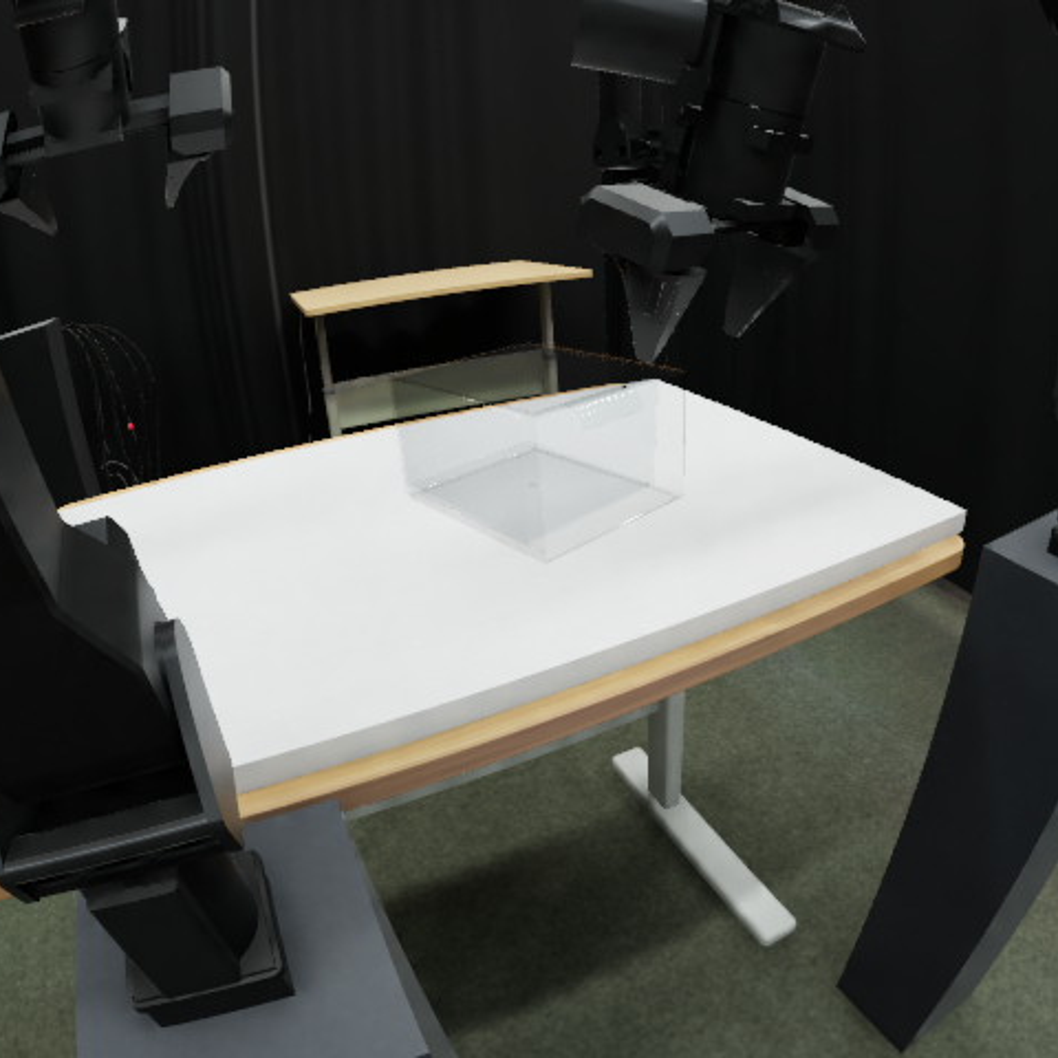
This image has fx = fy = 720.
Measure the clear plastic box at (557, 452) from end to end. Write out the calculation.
Real size ≈ 24.0 cm
Edges: (398, 452), (684, 452)
Apparent size = 684 − 398 = 286 px
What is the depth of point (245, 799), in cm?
32.5
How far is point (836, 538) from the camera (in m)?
0.521
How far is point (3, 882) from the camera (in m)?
0.142
